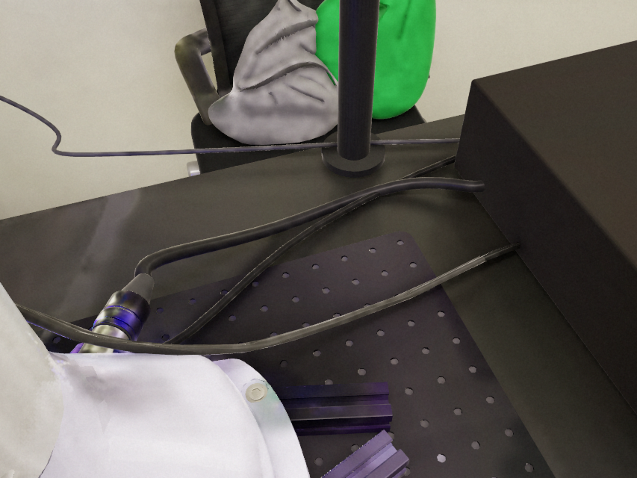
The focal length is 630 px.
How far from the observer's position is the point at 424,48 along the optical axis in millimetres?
1165

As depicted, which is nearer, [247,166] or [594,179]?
[594,179]

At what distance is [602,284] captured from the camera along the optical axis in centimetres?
43.8

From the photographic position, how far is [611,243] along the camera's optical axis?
416mm

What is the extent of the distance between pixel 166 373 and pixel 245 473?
0.065 meters

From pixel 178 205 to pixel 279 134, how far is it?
1.972 ft

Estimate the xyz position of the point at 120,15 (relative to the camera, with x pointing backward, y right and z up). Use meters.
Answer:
(-1.250, -0.388, 0.438)

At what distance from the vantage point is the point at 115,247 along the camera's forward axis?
54.9 centimetres

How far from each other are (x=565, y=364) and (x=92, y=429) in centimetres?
34.5

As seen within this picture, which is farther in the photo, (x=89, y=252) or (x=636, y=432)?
(x=89, y=252)

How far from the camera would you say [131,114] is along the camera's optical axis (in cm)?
142.8

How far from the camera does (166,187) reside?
1.955 feet

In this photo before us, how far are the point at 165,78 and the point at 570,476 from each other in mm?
1195

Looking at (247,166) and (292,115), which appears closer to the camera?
(247,166)

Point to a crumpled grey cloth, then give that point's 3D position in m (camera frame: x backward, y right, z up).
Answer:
[275,113], at (-1.135, -0.077, 0.225)

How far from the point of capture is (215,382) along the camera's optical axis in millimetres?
345

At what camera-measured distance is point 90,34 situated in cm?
126.6

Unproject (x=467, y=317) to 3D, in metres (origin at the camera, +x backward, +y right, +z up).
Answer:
(-0.500, 0.118, -0.062)
